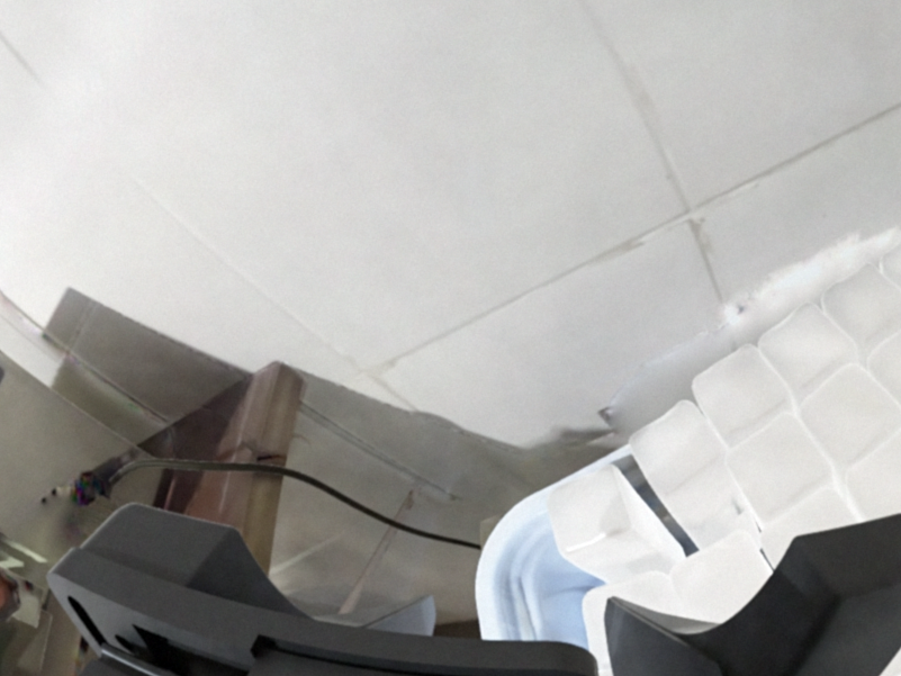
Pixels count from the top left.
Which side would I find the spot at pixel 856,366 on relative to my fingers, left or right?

Right, that's it.

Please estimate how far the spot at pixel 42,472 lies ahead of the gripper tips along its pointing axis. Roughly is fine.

Roughly 9 cm ahead of the tips.

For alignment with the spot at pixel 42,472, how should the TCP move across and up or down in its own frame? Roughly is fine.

Move the gripper 38 cm to the left and 7 cm down.

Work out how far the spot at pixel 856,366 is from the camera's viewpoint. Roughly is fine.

19 cm.

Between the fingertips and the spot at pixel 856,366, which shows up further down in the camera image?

In the camera image, the fingertips appear further down.

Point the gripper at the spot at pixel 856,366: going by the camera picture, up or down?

Needs to go up.

